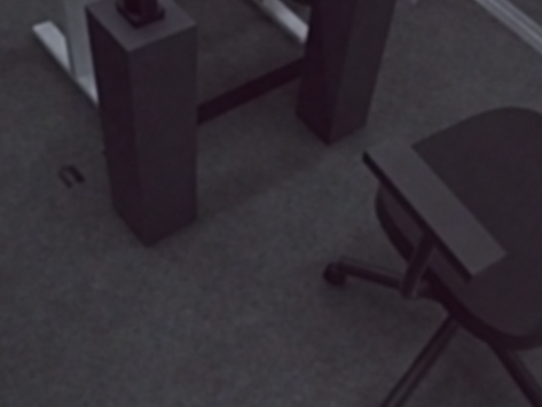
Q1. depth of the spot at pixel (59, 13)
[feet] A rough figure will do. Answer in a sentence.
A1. The depth is 8 ft.

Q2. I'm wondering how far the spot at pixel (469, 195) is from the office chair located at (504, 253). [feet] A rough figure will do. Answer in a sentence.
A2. I get 1 ft.

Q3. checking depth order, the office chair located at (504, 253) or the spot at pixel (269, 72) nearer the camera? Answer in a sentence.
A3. I'd say the office chair located at (504, 253).

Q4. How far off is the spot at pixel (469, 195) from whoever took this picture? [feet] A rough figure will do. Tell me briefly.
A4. Roughly 5 ft from the viewpoint.

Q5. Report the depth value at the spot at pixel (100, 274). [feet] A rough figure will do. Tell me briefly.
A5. Estimated at 6 ft.

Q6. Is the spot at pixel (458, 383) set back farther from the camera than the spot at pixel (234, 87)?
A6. Nope

